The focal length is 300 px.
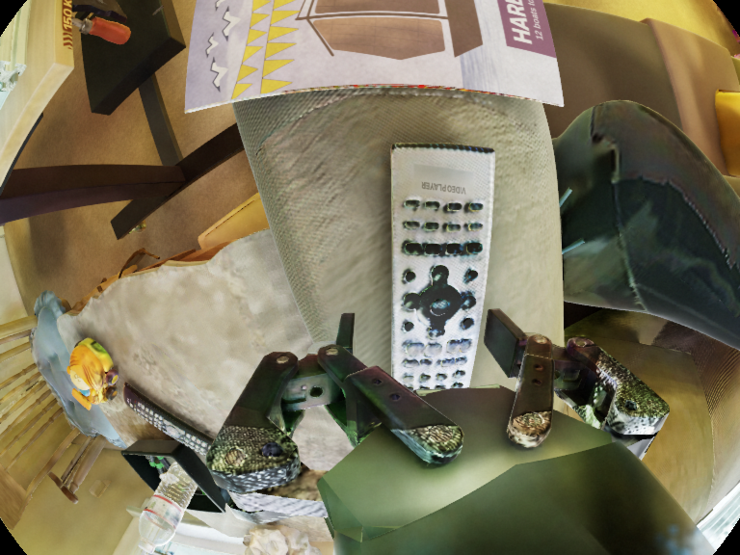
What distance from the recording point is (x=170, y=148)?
27.11 inches

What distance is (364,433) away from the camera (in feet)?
0.309

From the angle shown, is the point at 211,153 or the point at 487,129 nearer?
the point at 487,129

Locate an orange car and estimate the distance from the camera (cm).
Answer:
[95,366], 32.1 cm

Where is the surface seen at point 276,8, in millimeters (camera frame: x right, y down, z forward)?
(-55, -157, 122)

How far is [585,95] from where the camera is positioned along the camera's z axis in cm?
34.6

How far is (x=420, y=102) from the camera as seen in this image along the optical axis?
146 mm

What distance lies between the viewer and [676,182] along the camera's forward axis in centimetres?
13.1

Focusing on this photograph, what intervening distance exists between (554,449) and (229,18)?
247 mm

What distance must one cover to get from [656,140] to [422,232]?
198 millimetres

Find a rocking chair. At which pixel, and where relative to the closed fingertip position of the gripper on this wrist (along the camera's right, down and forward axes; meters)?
(85, 460), offset (-0.837, 0.495, 0.309)

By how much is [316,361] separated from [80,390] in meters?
0.532

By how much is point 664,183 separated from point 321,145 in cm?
23.8

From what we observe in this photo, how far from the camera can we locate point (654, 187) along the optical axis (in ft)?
0.470

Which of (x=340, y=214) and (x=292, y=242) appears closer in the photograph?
(x=340, y=214)

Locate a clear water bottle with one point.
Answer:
[151,530]

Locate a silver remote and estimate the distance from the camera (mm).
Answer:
[438,293], 149 mm

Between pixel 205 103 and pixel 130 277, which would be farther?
pixel 130 277

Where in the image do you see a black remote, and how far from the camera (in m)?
(161,418), 0.363 m

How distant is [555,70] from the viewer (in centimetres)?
13.6

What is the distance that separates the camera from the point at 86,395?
1.062ft

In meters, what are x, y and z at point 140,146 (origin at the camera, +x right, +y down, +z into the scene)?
(-0.811, -0.461, 0.789)
